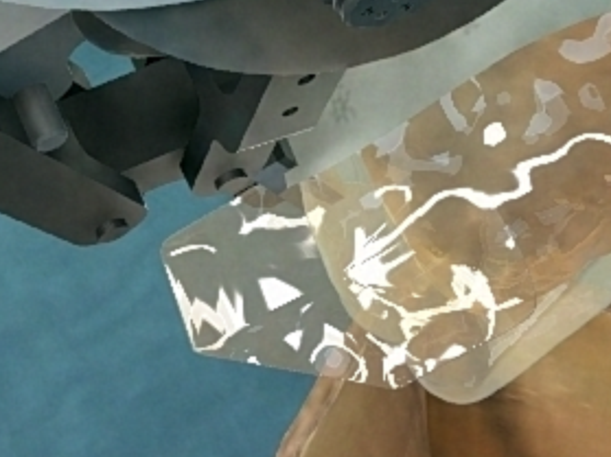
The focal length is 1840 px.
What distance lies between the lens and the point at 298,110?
24.5cm

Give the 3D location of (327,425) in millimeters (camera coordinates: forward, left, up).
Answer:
(364, -4, -39)

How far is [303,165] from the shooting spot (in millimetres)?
283

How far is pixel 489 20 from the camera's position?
0.913ft

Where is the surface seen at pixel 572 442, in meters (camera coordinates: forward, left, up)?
(0.420, -0.061, -0.049)

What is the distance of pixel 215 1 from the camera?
0.536 feet

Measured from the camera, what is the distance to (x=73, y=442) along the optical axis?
20.79 inches

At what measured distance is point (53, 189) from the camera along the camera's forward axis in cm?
24.7

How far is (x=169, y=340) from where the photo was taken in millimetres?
538

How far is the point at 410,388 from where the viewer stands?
41.2cm

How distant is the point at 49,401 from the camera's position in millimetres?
534
